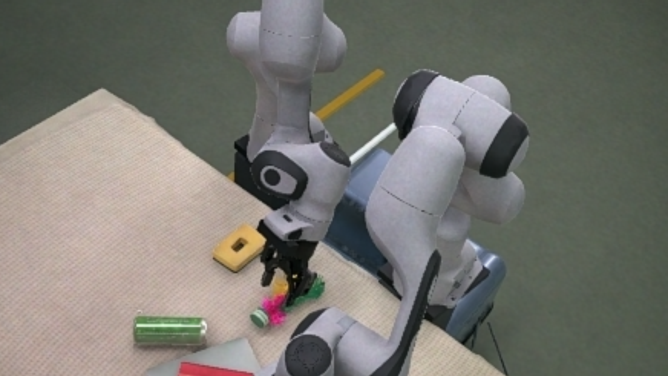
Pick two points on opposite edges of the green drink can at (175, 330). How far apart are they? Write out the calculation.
Actual size ≈ 14.3 cm
Edge pixels: (133, 330), (206, 330)
Size in pixels = 206 - 133 = 73 px
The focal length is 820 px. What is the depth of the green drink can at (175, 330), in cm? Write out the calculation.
Distance from the camera = focal length × actual size / size in pixels = 820 × 14.3 / 73 = 160.6 cm
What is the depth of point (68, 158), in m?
1.930
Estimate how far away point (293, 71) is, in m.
1.426
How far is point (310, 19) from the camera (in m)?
1.382
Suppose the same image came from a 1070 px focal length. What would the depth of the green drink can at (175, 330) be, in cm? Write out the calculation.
Distance from the camera = focal length × actual size / size in pixels = 1070 × 14.3 / 73 = 209.6 cm
